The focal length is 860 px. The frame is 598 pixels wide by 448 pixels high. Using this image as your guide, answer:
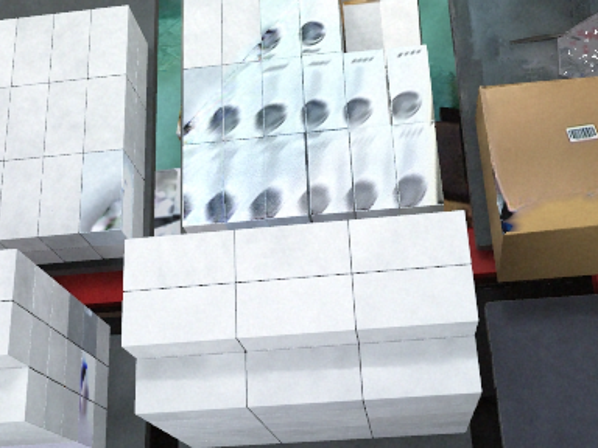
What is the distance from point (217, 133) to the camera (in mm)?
1393

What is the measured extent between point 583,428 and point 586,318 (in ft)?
0.552

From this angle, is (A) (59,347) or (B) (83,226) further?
(B) (83,226)

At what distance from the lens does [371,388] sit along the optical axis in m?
1.023

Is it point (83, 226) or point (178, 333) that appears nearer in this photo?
point (178, 333)

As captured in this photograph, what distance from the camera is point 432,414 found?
113.1 cm

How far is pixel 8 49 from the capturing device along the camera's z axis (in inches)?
59.19

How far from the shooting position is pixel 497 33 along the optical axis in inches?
60.62

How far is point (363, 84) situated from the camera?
4.590 ft

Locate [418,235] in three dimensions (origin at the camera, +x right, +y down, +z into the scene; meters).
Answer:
(0.140, 0.014, 1.022)

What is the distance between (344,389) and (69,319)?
44.2 cm

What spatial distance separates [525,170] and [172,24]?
166.3cm

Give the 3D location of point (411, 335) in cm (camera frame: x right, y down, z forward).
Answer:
(13.3, 13.1, 102.1)

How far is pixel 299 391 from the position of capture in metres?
1.031

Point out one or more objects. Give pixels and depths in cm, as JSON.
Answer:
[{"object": "white fan box", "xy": [413, 86], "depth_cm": 138.7}]

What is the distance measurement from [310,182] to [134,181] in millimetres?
315

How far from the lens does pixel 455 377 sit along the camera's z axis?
101.6cm

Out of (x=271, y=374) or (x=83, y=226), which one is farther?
(x=83, y=226)
